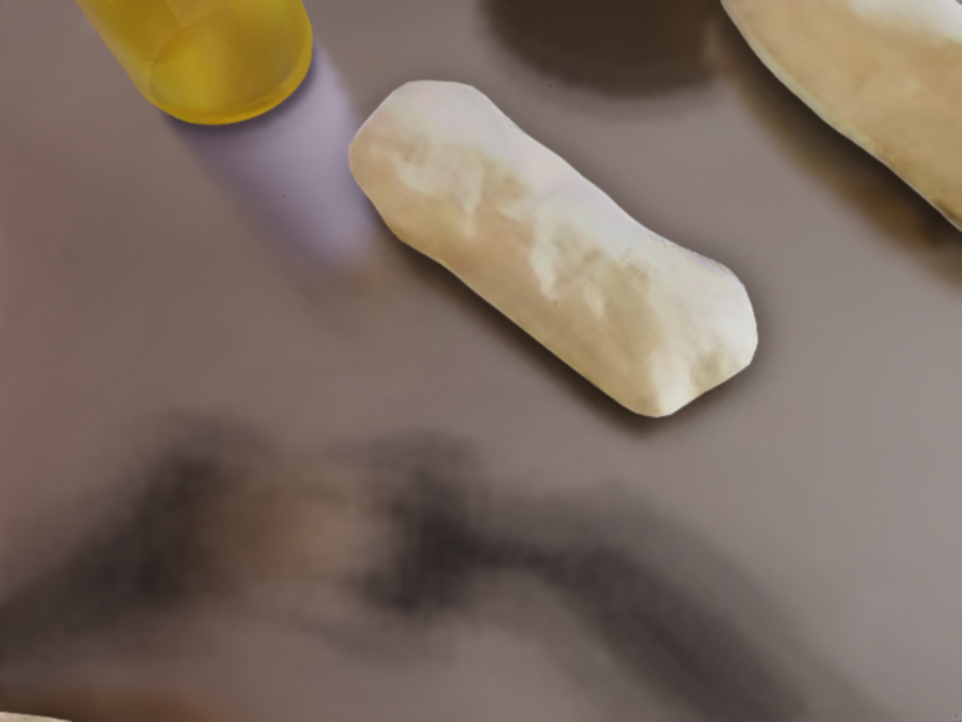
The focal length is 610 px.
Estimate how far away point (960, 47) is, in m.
0.172
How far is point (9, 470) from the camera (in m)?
0.187
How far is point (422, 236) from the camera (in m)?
0.180
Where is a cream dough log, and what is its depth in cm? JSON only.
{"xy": [539, 258], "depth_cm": 16.3}
